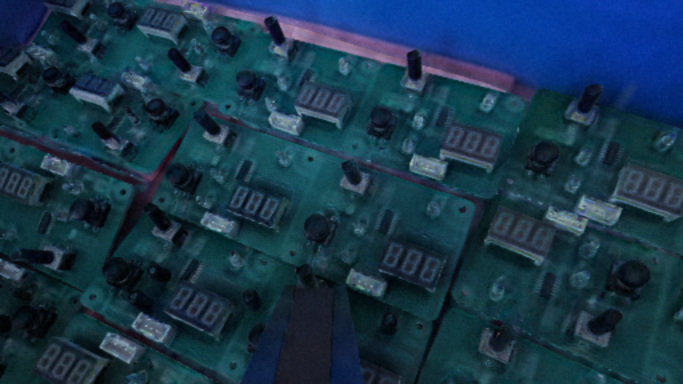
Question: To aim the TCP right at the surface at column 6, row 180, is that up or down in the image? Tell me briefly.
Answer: Looks like up.

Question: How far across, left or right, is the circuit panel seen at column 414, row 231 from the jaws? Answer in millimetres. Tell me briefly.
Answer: Something like 39mm right.

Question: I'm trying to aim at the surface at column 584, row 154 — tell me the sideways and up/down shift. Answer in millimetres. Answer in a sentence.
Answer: That's 108mm right and 54mm up.

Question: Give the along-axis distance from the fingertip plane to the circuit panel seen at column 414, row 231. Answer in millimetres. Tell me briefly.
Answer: About 28mm along the axis.

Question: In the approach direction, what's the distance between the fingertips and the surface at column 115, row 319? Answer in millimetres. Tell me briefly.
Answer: 19mm from the fingertips.

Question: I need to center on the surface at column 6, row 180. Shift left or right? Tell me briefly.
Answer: Going by the photo, left.

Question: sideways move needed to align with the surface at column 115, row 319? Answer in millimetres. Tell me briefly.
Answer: 83mm left, more or less.

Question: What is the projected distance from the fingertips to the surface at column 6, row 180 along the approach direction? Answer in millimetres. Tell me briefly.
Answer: Approximately 56mm.

